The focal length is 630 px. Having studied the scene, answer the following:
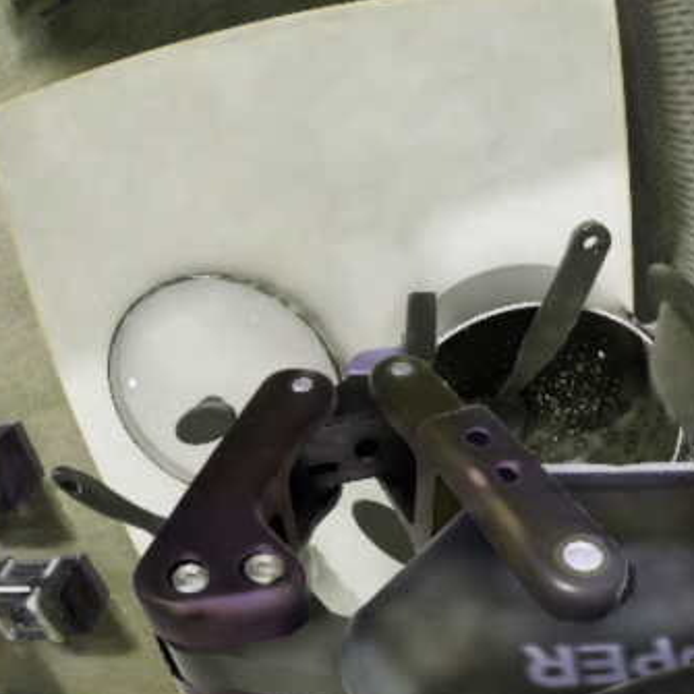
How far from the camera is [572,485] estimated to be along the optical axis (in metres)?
0.089

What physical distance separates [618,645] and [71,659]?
1.954 metres

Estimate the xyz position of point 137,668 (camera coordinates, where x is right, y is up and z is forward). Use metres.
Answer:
(-0.610, -0.879, 1.544)

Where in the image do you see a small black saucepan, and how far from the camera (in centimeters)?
[92,492], 52.4 centimeters

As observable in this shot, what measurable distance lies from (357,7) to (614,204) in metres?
0.256

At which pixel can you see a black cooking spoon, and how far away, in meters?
(579, 266), 0.357 meters

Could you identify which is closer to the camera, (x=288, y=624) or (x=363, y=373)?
(x=288, y=624)

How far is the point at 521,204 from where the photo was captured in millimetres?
478

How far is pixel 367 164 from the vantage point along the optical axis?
0.482m

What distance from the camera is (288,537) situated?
0.104 metres

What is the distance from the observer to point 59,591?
4.047 feet

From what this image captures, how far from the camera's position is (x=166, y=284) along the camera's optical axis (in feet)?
1.744

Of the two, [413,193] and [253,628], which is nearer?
[253,628]

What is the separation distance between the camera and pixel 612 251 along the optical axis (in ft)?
1.583

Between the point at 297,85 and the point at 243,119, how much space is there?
5.1cm

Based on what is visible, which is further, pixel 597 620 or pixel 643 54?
pixel 643 54

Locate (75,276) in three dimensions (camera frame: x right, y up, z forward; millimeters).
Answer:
(-257, 66, 557)

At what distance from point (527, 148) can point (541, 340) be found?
16.0 centimetres

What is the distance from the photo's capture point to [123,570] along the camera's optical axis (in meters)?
1.367
